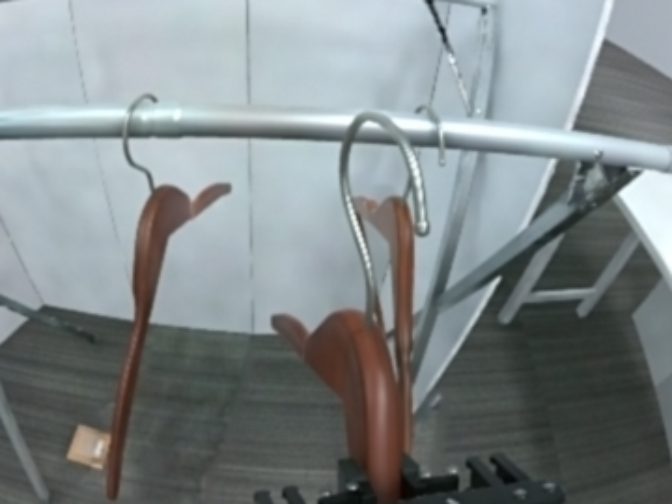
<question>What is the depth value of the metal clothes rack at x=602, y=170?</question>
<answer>Looks like 35.4 centimetres.</answer>
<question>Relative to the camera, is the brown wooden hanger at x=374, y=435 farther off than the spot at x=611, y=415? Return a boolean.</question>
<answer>False</answer>
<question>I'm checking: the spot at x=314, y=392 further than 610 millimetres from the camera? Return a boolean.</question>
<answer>True</answer>
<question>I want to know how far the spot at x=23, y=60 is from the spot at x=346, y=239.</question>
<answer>Somewhere around 98.0 centimetres.</answer>
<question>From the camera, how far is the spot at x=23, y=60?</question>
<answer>It's roughly 80.6 centimetres from the lens.</answer>
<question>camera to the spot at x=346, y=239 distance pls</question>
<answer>I'd say 126.1 centimetres.</answer>
